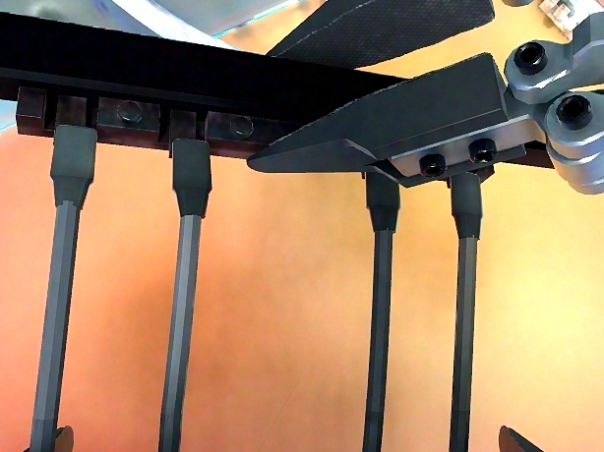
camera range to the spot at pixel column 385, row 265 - 14 centimeters
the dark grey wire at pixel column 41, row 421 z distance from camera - 12 centimeters
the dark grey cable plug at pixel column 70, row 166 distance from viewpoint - 12 centimeters
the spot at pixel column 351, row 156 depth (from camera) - 14 centimeters
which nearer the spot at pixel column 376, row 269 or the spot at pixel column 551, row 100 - the spot at pixel column 551, row 100
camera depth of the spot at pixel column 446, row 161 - 13 centimeters
